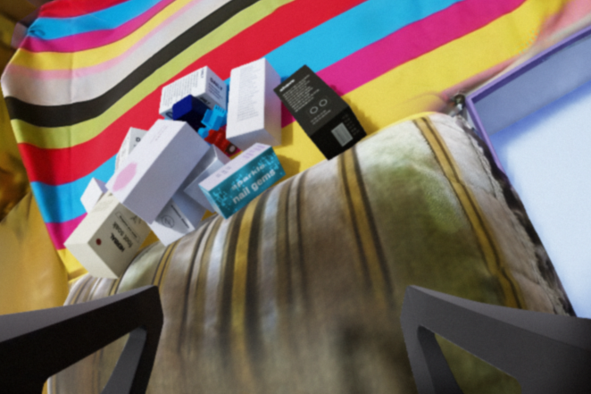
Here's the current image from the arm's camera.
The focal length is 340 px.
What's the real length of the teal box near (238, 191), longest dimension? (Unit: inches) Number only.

3

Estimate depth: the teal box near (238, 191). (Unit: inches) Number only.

11

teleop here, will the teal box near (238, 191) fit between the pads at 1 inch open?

Nope

